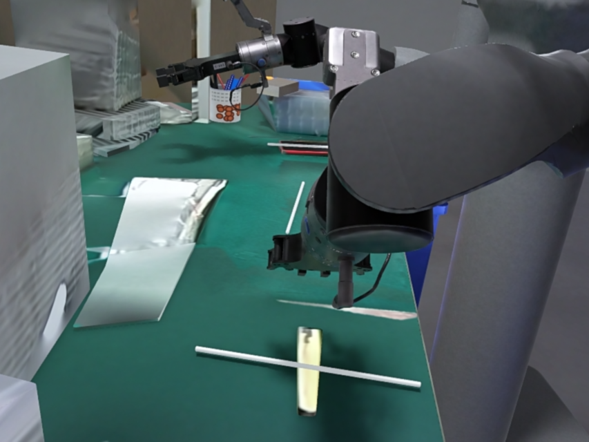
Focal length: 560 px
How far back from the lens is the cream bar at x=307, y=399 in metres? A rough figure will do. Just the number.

0.50

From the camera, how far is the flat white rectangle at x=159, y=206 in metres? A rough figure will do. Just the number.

0.87

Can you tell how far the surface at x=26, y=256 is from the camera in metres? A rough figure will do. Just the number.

0.48

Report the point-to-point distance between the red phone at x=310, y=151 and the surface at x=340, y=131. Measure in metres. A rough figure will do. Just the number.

0.93

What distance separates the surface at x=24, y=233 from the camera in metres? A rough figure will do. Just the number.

0.47

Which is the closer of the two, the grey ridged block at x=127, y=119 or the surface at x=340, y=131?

surface at x=340, y=131

